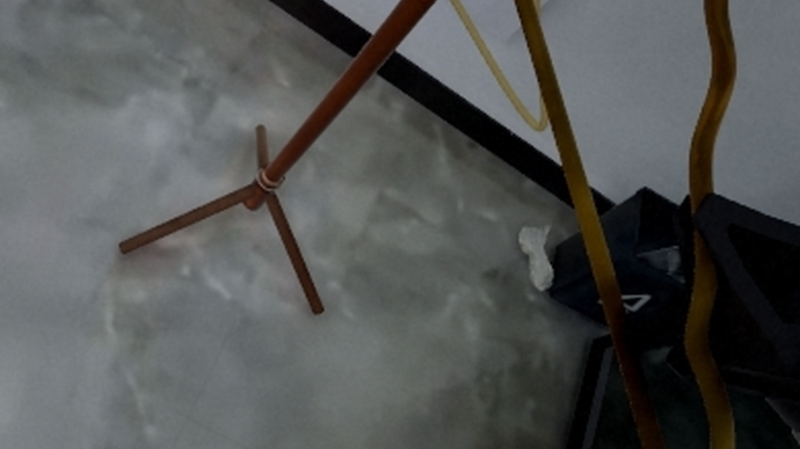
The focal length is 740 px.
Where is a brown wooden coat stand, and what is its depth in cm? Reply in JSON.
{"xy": [413, 9], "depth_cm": 83.2}
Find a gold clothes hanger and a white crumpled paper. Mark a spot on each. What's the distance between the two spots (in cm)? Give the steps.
Gold clothes hanger: at (552, 91), depth ≈ 39.1 cm
White crumpled paper: at (538, 259), depth ≈ 169.3 cm
Offset across the image ≈ 40.0 cm
Depth offset = 169.3 − 39.1 = 130.2 cm
Total distance = √(offset across the image² + depth offset²) = √(40.0² + 130.2²) = 136.2 cm
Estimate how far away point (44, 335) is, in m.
1.24
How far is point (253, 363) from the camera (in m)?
1.38
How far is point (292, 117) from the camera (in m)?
1.57
